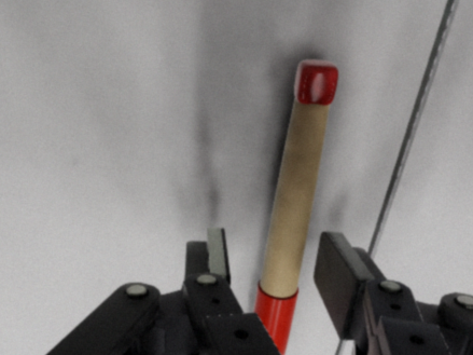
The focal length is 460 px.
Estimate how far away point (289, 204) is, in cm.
15.8
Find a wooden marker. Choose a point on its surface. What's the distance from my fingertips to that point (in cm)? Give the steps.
Where the fingertips would meet: pixel (269, 250), depth ≈ 17.2 cm
Wooden marker: pixel (307, 86), depth ≈ 13.7 cm
Forward = object depth − fingertip depth = 13.7 − 17.2 = -3.5 cm
Right of the fingertips ≈ 0.6 cm
Down from the fingertips ≈ -4.9 cm
Total distance = √(forward² + right² + down²) = √((-3.5)² + 0.6² + (-4.9)²) = 6.1 cm
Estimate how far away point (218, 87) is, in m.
0.149
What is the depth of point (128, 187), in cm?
17.0
